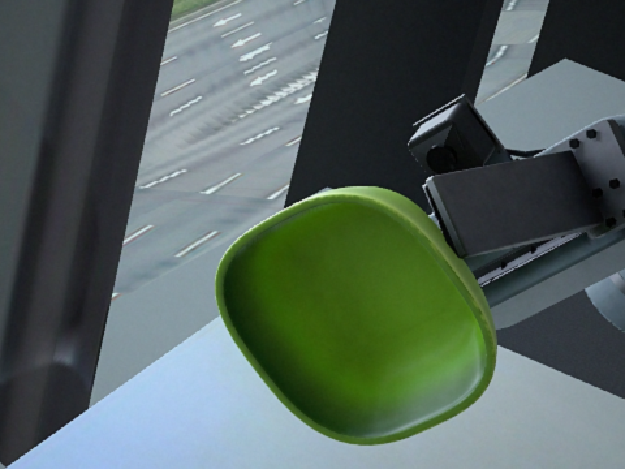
How far off is the spot at (512, 433) from whoever took this picture?
Approximately 5.4 ft.
closer one? the spot at (408, 293) / the spot at (241, 440)
The spot at (408, 293) is closest.
Find the depth of the spot at (177, 409).
About 5.1 ft.
what depth is the spot at (521, 163) at
Somewhere near 2.4 ft.
